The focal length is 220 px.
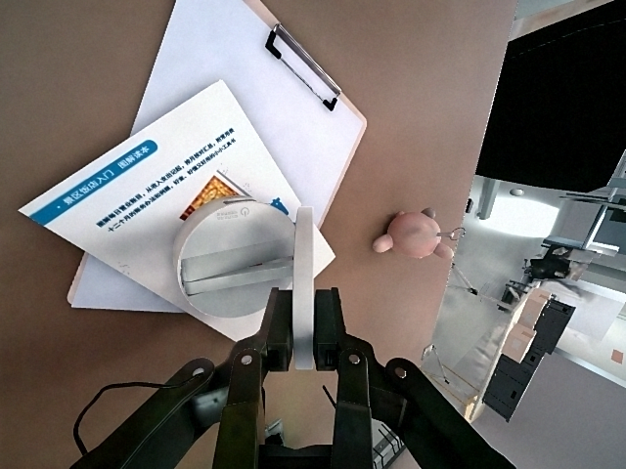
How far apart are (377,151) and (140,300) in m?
0.349

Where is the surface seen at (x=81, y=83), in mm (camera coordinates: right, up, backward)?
(-162, 106, -156)

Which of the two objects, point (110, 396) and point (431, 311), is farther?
point (431, 311)

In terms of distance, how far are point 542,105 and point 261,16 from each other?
833mm

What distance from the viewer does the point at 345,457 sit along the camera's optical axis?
63 millimetres

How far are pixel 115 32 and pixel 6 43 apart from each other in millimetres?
58

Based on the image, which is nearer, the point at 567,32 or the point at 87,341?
the point at 87,341

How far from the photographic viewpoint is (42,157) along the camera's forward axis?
0.157 meters

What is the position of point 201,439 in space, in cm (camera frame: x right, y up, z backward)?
(-15.7, -29.0, -31.7)

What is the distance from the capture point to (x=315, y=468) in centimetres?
6.6

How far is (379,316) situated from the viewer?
0.504 meters

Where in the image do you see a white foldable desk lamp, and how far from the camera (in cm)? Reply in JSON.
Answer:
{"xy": [224, 244], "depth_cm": 19.2}

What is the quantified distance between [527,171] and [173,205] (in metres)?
0.949

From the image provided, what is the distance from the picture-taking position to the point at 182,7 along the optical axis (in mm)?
170

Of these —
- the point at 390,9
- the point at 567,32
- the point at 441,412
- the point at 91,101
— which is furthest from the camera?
the point at 567,32

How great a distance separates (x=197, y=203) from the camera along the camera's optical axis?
0.203m

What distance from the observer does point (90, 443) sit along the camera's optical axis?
0.762ft

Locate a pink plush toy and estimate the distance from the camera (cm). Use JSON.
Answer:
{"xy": [420, 234], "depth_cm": 35.3}

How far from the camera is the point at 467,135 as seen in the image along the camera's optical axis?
1.590 feet
